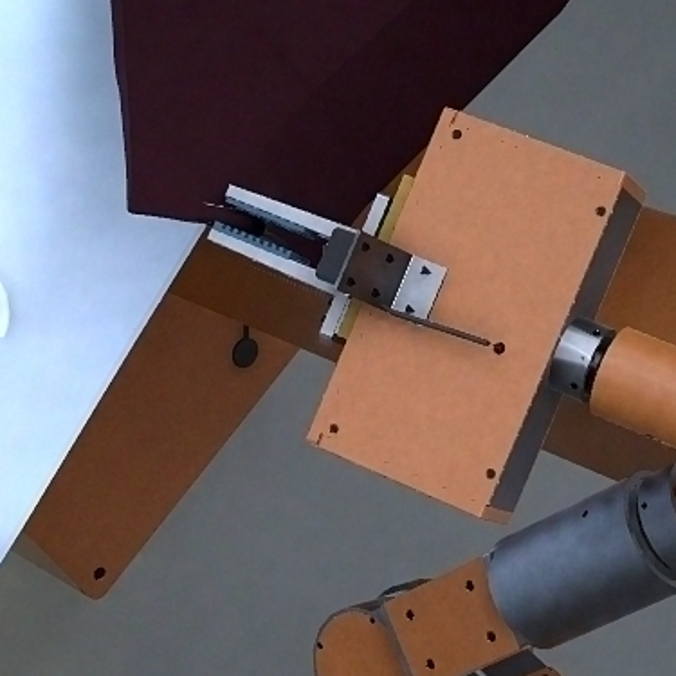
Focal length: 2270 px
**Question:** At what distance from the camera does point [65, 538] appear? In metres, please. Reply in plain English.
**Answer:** In camera coordinates, point [65, 538] has a depth of 1.94 metres.

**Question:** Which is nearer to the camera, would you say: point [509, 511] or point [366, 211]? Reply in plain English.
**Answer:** Between point [366, 211] and point [509, 511], the nearer to the camera turns out to be point [509, 511].

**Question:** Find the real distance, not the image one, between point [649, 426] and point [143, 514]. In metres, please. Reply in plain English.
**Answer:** Straight-line distance, point [649, 426] to point [143, 514]: 1.10 metres.

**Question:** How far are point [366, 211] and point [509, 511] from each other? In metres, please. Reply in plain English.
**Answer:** A straight line from point [366, 211] to point [509, 511] would be 0.63 metres long.

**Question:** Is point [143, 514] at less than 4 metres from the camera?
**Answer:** Yes.

